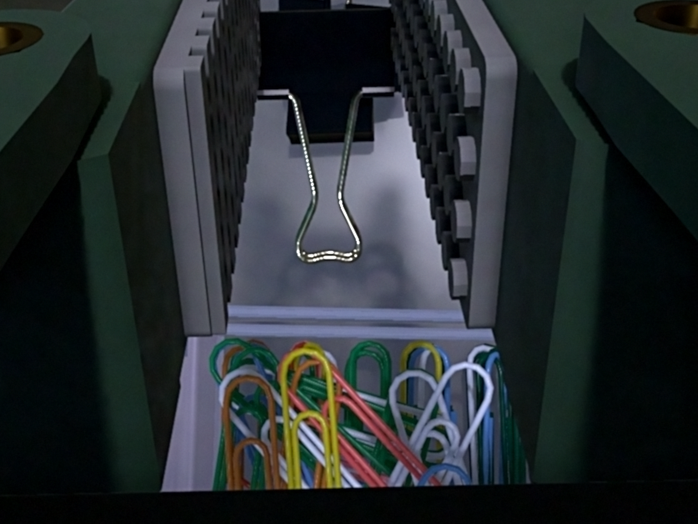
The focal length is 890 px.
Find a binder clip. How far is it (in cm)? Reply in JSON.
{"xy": [328, 44], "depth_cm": 12.0}
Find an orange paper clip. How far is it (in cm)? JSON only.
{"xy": [259, 380], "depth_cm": 17.0}
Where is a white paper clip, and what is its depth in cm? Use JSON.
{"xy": [443, 380], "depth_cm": 16.9}
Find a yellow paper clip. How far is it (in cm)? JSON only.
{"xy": [283, 382], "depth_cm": 16.9}
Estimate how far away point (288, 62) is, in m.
0.12
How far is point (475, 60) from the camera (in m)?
0.06
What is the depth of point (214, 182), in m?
0.06
